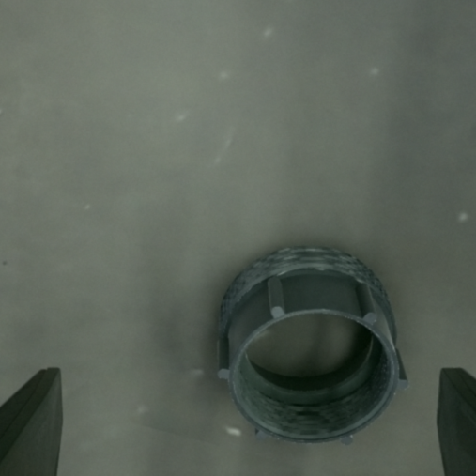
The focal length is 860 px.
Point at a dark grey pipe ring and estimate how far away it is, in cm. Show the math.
Location: (295, 269)
Opposite edges: (313, 246), (313, 443)
Apparent span = 443 - 246 = 197 px
True span ≈ 6.2 cm
Depth = focal length * true span / apparent span = 860 * 6.2 / 197 = 27.1 cm
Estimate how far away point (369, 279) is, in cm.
26.6
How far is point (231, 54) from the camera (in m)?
0.243
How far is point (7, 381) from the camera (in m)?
0.297
